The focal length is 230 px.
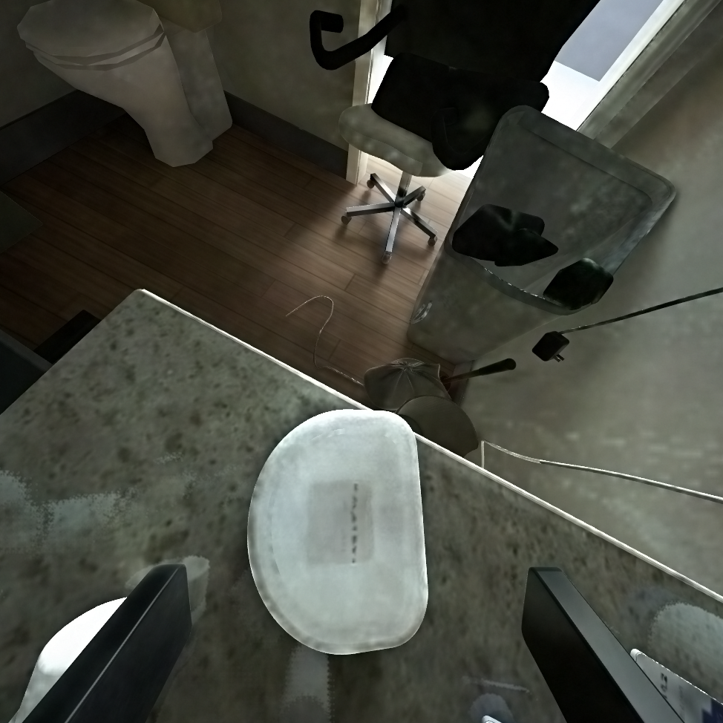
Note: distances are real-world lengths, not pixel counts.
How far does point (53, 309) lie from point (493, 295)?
1.666 metres

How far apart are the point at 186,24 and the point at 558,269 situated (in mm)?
1799

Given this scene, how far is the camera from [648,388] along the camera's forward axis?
38.3 cm

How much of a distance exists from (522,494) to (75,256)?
174.7cm

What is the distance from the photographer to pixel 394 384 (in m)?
0.862

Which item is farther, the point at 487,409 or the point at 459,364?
the point at 459,364

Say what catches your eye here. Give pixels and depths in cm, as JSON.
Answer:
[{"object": "office chair", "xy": [448, 26], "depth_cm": 77.3}, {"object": "white container", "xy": [344, 464], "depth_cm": 9.1}, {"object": "laundry hamper", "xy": [531, 205], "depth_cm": 68.1}, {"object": "long white cord", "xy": [695, 494], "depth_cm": 24.6}, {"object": "plunger", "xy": [508, 365], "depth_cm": 64.4}]

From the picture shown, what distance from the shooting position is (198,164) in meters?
1.265

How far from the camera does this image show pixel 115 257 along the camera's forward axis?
40.79 inches

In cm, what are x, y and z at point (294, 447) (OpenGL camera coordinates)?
(-2.6, -3.3, -9.0)

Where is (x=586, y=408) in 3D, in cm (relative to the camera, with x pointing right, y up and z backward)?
(44.1, -9.0, -46.0)

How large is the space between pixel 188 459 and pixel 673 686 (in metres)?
0.223

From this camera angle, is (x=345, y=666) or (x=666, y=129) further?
(x=666, y=129)

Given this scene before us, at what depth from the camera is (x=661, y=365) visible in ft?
1.250

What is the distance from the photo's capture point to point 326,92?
42.36 inches

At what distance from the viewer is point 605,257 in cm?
52.7

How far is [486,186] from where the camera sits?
0.723 m

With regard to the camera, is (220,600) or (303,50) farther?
(303,50)
